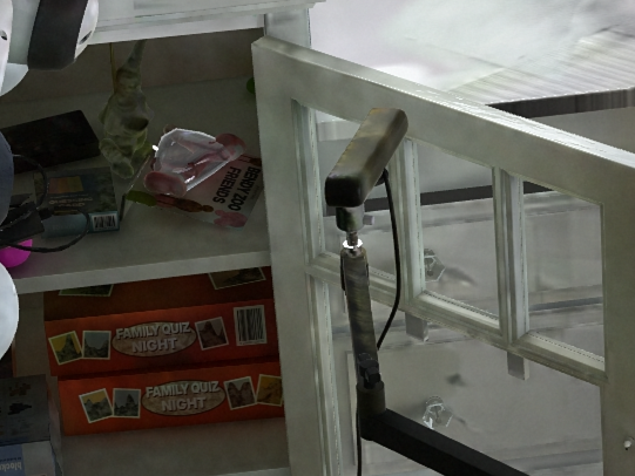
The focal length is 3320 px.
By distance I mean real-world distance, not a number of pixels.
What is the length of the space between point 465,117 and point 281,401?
0.670 m

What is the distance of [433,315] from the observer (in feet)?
11.136

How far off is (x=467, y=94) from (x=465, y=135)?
0.788 feet

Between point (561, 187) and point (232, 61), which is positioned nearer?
point (561, 187)

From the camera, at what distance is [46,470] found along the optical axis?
3713 mm

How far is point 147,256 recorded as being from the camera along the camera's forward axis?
3.586 meters

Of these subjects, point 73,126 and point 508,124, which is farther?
point 73,126

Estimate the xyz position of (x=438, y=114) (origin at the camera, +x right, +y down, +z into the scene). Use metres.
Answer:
(0.118, -0.121, 3.256)

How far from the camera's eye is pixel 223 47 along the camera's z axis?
3.901m

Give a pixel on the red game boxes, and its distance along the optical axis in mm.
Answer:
[203, 399], 3792 mm

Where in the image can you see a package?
(175,164)

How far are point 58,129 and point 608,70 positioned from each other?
67.5cm

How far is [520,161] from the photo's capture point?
10.534 feet

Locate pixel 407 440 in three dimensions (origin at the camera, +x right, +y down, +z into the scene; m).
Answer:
(0.077, 0.172, 2.824)

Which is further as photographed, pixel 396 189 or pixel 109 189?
pixel 109 189

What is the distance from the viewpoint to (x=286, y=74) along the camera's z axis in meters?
3.375

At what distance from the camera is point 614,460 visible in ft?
10.870

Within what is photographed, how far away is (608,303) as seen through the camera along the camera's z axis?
3219 millimetres

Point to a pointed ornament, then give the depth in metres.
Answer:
(125, 135), 3.740 metres

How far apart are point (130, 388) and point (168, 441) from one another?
7.4 centimetres
